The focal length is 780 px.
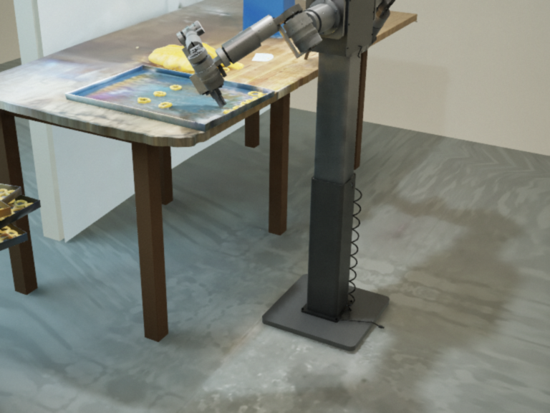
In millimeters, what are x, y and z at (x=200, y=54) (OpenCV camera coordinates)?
(-265, -542, 2790)

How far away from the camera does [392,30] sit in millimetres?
4621

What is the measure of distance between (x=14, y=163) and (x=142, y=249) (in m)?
0.790

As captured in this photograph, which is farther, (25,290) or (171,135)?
(25,290)

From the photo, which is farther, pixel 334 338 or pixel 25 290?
pixel 25 290

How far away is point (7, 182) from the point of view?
11.998ft

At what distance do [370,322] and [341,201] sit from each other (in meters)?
0.642

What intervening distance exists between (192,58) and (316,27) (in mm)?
479

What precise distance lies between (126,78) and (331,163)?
3.397ft

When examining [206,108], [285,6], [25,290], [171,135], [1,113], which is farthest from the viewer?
[285,6]

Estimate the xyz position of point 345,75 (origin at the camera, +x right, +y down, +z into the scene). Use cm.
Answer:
(29.0, -53.8, 320.8)

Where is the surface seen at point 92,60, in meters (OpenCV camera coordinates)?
(-0.905, -0.724, 3.869)

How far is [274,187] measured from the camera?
442.3 centimetres

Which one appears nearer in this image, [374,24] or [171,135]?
[171,135]

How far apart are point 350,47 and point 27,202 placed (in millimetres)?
1394

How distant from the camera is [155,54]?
3.828m

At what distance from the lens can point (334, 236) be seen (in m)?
3.533

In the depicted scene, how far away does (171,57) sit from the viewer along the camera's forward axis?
12.316 ft

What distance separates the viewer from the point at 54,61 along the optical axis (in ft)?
12.623

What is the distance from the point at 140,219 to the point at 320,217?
31.67 inches

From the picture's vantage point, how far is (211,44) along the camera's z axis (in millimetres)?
4201

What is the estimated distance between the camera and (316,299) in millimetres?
3720

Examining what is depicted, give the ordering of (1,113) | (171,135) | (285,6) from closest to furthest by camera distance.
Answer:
1. (171,135)
2. (1,113)
3. (285,6)
